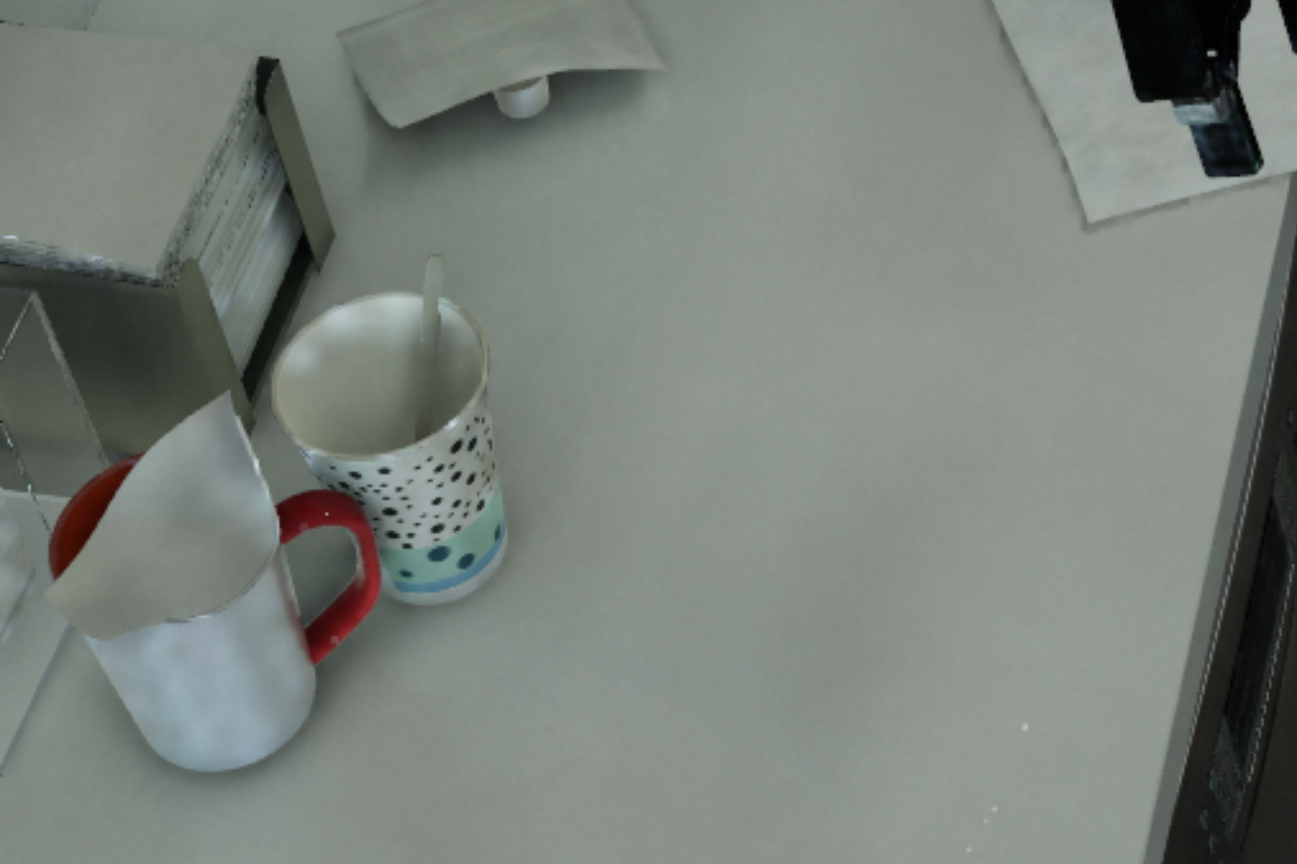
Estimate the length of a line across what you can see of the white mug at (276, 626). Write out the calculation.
Actual size ≈ 11.6 cm
Endpoints: (136, 721), (379, 558)
Size in the image = √((379 − 136)² + (721 − 558)²) = 293 px
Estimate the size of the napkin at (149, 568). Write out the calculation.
Actual size ≈ 9.4 cm
Endpoints: (84, 634), (257, 461)
Size in the image = √((257 − 84)² + (634 − 461)²) = 245 px
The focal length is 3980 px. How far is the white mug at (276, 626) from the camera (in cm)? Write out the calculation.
Depth = focal length × actual size ÷ size in the image = 3980 × 11.6 ÷ 293 = 157.6 cm
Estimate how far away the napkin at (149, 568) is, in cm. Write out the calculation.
Depth = focal length × actual size ÷ size in the image = 3980 × 9.4 ÷ 245 = 152.7 cm
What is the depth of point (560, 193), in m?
1.810
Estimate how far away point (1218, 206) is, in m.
1.748
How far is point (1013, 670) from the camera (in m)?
1.591
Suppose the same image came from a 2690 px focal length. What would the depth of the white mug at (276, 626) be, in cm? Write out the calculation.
Depth = focal length × actual size ÷ size in the image = 2690 × 11.6 ÷ 293 = 106.5 cm
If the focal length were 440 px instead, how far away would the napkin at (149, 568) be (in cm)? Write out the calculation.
Depth = focal length × actual size ÷ size in the image = 440 × 9.4 ÷ 245 = 16.9 cm
